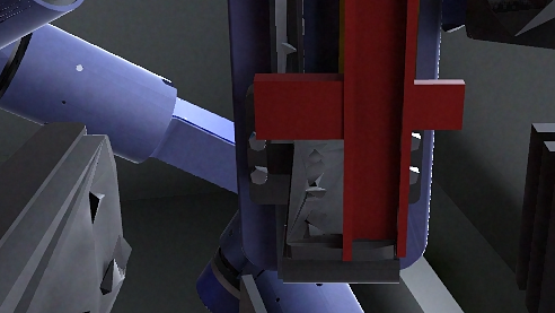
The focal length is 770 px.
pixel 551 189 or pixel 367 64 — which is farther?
pixel 367 64

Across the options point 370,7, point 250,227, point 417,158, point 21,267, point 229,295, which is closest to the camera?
point 21,267

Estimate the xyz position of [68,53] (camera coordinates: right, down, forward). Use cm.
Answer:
(-15.4, -7.6, 57.9)

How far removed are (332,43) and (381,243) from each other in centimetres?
7.6

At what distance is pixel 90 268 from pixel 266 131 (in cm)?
3.6

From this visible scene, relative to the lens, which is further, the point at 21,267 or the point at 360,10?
the point at 360,10

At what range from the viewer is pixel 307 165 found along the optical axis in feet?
0.40

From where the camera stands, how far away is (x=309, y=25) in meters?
0.17

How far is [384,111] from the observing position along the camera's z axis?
94mm

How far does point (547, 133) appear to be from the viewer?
2.51 inches

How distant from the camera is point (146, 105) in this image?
1.982ft

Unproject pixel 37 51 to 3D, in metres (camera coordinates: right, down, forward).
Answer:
(-0.172, -0.076, 0.566)

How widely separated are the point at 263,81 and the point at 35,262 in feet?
0.15

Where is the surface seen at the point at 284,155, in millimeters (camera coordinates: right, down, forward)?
(1, 0, 137)

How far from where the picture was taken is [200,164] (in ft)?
2.13

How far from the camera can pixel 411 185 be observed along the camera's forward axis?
0.17 meters

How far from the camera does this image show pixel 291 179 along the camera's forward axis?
0.405ft

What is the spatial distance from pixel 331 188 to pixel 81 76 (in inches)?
19.42

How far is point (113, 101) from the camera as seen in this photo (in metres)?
0.59

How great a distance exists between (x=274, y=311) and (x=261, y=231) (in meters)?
0.44

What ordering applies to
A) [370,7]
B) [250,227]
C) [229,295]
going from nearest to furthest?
[370,7], [250,227], [229,295]

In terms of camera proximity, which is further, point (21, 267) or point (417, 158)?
point (417, 158)

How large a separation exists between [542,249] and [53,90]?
21.46 inches
